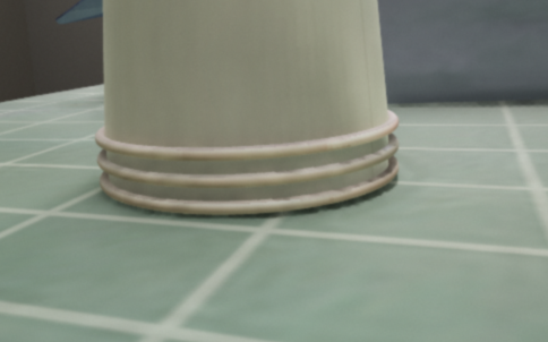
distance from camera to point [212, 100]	11.1 centimeters
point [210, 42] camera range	11.0 centimeters
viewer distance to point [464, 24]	24.1 centimeters
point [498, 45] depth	24.1 centimeters
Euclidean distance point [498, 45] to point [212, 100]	16.8 centimeters
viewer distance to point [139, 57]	11.6 centimeters
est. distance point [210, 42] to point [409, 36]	15.5 centimeters
